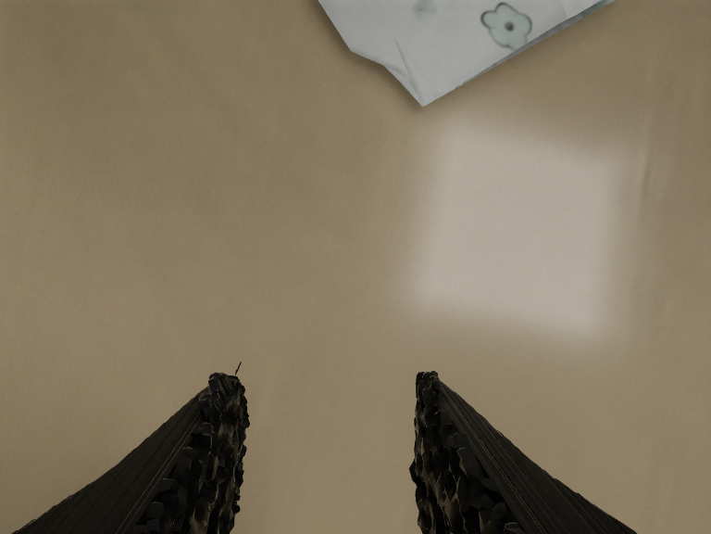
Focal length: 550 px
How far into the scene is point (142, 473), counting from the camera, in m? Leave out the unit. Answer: 0.061
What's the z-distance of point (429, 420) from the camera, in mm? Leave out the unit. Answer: 86
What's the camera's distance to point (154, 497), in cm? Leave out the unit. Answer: 5.6
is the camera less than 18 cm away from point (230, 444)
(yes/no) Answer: Yes
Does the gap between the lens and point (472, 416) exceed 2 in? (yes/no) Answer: Yes
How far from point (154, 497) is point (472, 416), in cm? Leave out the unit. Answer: 4.3
